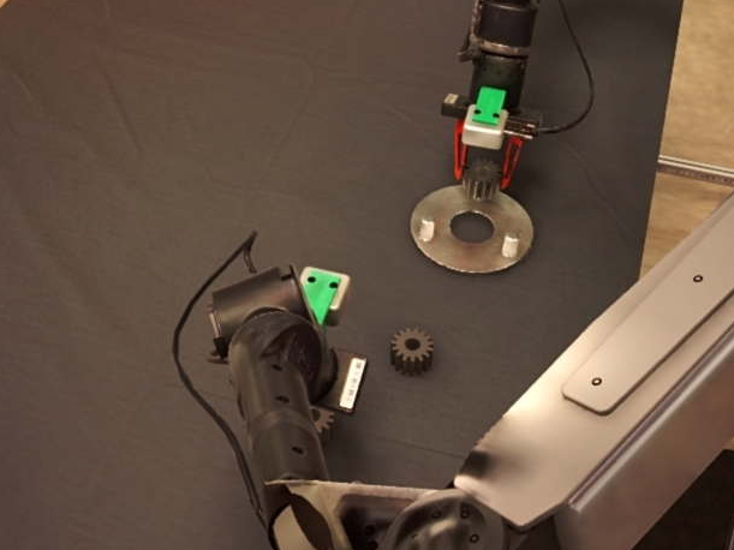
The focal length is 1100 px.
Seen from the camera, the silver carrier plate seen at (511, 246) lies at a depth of 1.18 metres.
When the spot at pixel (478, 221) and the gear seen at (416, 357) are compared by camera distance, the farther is the spot at pixel (478, 221).
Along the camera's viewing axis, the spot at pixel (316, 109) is 1.36 metres out.
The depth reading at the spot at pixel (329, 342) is 1.12 metres.
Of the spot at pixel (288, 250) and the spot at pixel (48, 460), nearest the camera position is the spot at pixel (48, 460).
